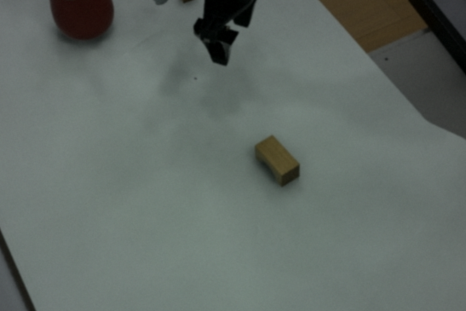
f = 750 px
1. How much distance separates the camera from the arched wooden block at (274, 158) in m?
0.948
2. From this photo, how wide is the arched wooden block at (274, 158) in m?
0.032
